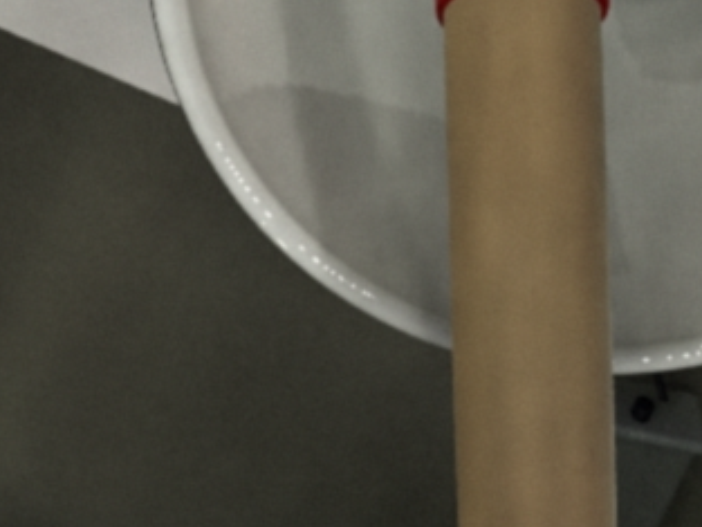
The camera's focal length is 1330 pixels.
Checking the surface at (238, 319) against the wooden marker seen at (552, 359), the one with less depth is the wooden marker seen at (552, 359).
The z-distance from the camera to the surface at (84, 350) is 1.26 metres.
The surface at (202, 276) sits 1.19 metres from the camera.
Looking through the camera, the surface at (433, 162) is about 0.16 metres away.
Measured from the camera, the farther of the surface at (75, 355) and the surface at (351, 173) is the surface at (75, 355).
Measured from the camera, the surface at (346, 402) is 1.26 metres away.
